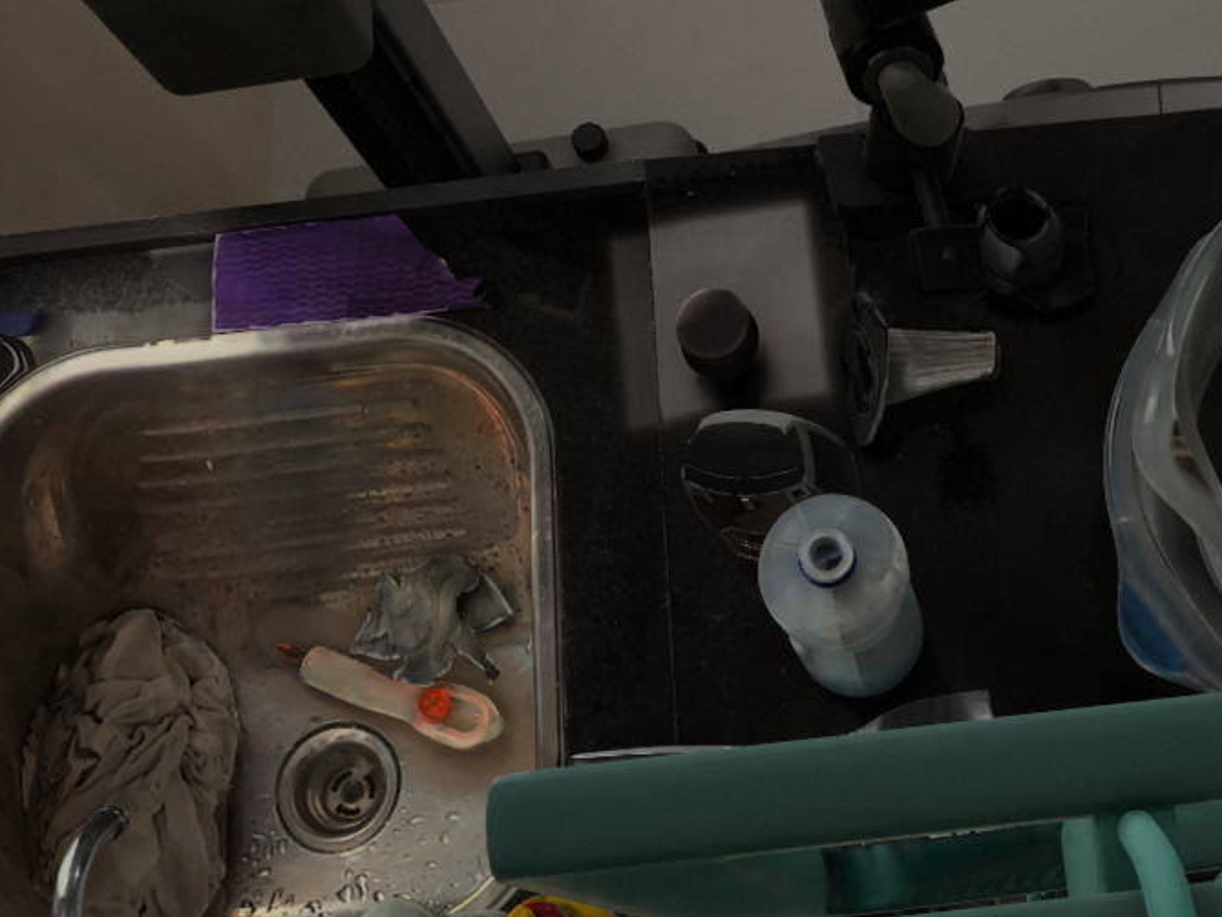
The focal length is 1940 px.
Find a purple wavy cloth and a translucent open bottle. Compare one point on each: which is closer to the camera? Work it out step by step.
Purple wavy cloth: pixel (327, 276), depth ~ 143.0 cm
Translucent open bottle: pixel (837, 623), depth ~ 109.1 cm
Compare the depths: 109.1 < 143.0
Closer: translucent open bottle
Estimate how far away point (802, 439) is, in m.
1.210
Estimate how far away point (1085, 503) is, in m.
1.336
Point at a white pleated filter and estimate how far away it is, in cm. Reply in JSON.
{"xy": [941, 364], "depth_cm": 132.5}
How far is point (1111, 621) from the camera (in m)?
1.306
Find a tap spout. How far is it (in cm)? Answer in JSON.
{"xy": [66, 901], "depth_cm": 108.7}
